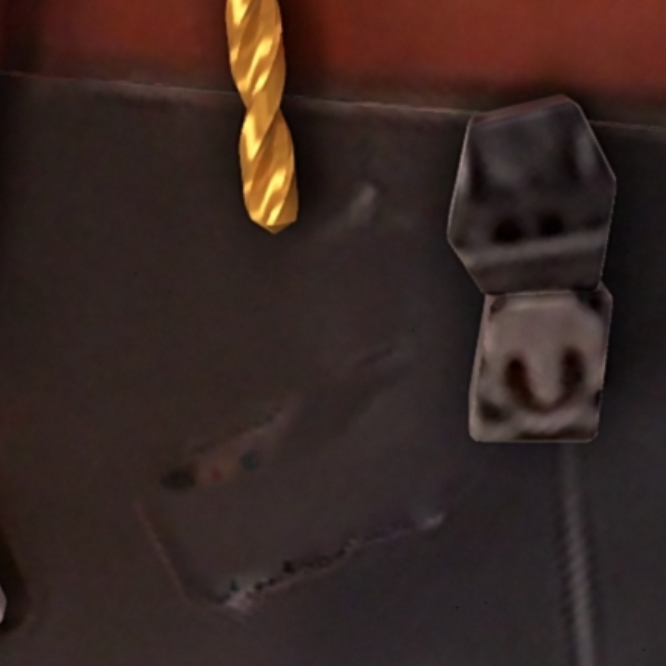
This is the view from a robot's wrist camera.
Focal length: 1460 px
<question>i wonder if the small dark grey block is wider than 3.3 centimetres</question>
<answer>No</answer>
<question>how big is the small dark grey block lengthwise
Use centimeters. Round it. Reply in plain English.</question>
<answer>It measures roughly 4 centimetres.</answer>
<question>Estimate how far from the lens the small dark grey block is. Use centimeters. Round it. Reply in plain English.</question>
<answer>That's 18 centimetres.</answer>
